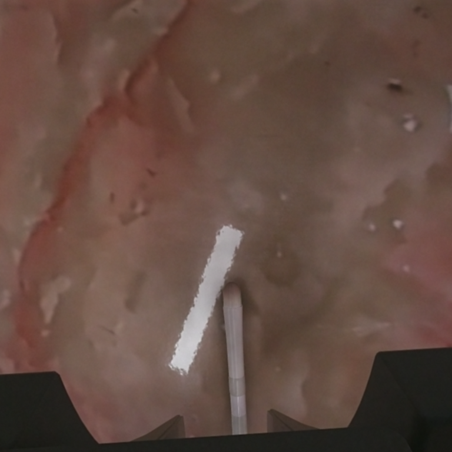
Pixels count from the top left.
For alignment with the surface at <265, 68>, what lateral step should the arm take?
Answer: Right 2.0 cm.
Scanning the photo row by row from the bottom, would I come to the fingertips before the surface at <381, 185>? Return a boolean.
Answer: True.
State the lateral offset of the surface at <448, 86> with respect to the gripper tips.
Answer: Right 8.4 cm.
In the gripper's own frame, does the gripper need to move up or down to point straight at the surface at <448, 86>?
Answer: Up.
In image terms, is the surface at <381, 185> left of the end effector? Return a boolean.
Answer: False
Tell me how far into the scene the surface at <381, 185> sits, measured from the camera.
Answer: About 15.2 cm.
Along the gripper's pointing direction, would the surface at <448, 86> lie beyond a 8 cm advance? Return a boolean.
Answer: False
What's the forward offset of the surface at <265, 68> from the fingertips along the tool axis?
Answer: About 7.2 cm.
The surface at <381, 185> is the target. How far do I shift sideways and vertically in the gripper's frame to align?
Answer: Right 6.4 cm / up 8.3 cm.
